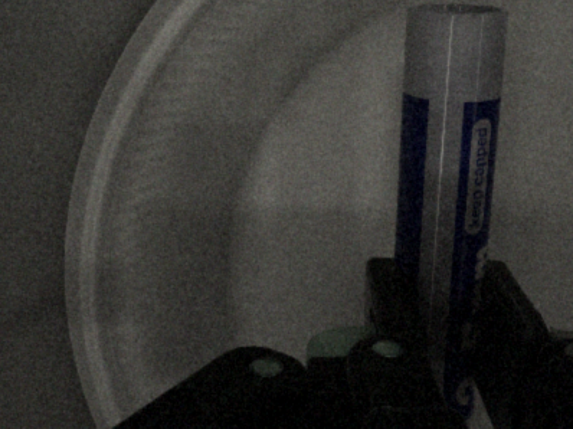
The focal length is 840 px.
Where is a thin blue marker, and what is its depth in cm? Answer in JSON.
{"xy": [451, 164], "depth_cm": 14.9}
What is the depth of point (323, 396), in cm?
12.3
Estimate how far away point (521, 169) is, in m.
0.210
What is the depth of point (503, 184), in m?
0.211
